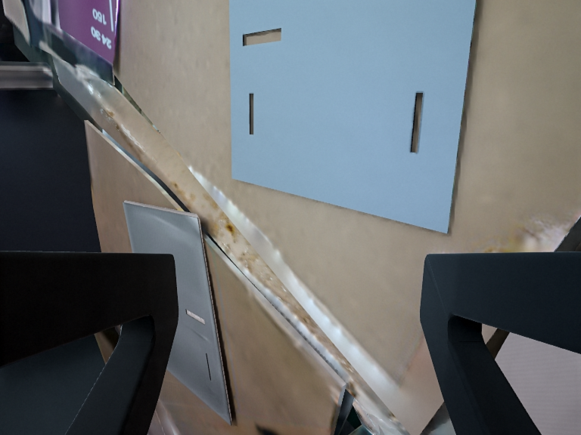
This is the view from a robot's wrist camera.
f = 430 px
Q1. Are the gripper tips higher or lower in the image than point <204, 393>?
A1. higher

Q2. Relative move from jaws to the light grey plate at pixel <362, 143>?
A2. 3.9 centimetres to the right, 0.9 centimetres up, 17.0 centimetres forward

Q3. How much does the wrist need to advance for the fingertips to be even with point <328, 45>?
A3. about 19.3 centimetres

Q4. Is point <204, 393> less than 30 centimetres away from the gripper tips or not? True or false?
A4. false

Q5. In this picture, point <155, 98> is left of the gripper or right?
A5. left

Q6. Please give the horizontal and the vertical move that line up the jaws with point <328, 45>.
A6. 2.1 centimetres to the right, 6.3 centimetres up

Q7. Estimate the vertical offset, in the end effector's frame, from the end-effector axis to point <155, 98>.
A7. 3.1 centimetres up

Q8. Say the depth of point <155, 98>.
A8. about 44.3 centimetres

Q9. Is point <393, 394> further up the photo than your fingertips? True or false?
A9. false

